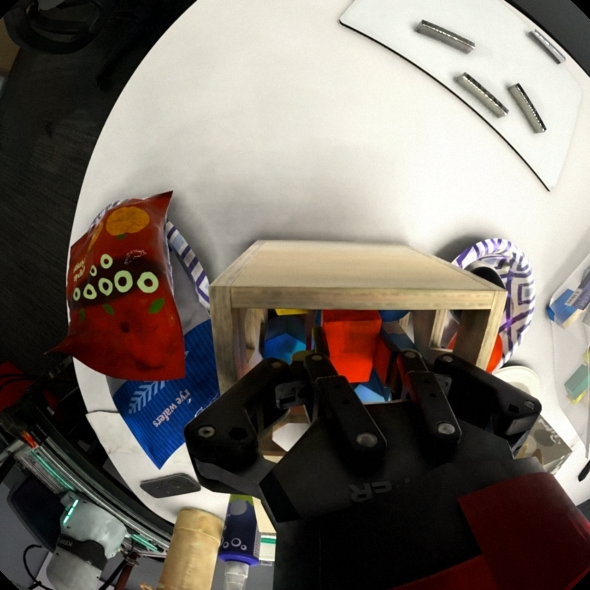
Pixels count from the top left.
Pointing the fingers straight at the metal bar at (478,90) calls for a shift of 142 millimeters right and 212 millimeters up.
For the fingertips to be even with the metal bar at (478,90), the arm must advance 64 millimeters.
